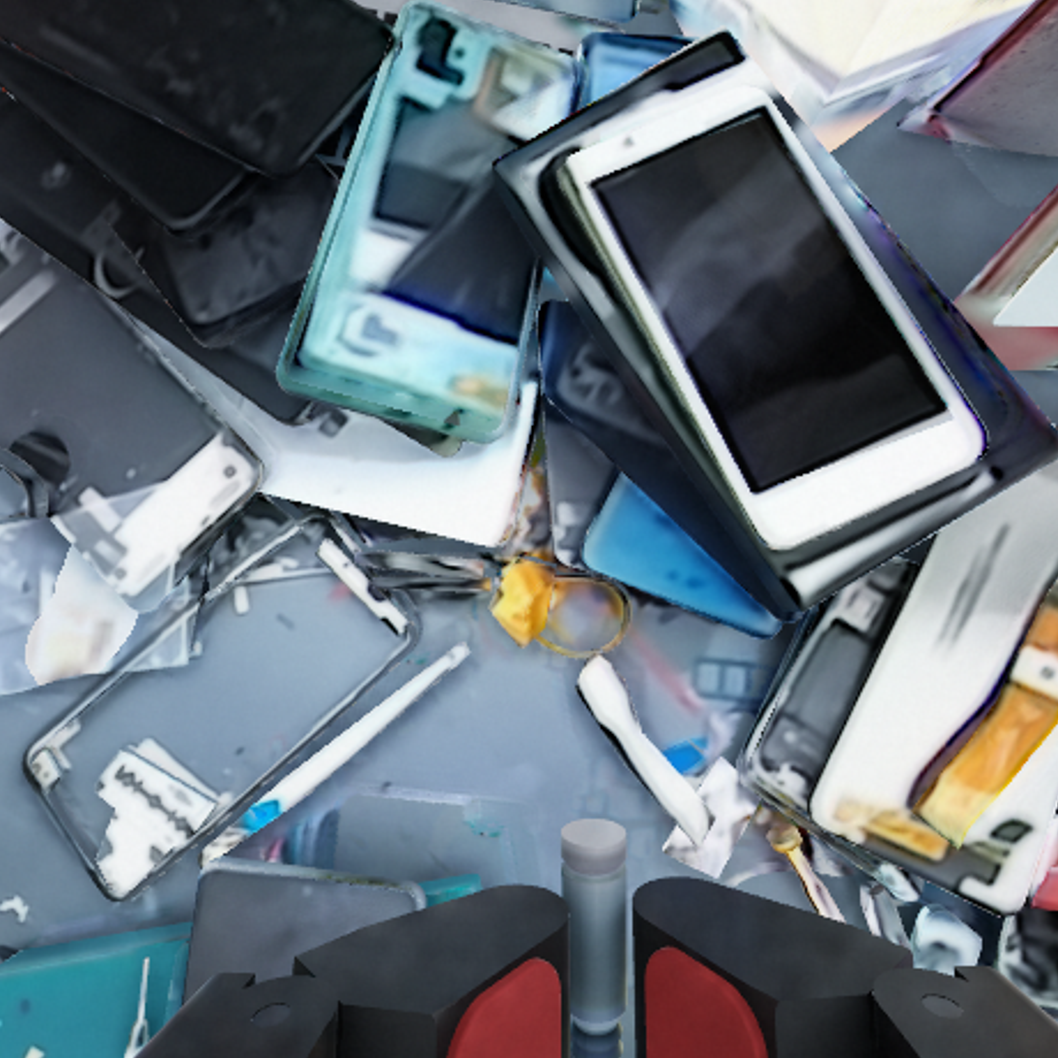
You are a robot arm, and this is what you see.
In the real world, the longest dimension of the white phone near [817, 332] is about 15.0 cm.
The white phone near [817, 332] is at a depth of 20.3 cm.
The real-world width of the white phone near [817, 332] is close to 7.8 cm.
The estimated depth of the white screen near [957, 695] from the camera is 21.8 cm.
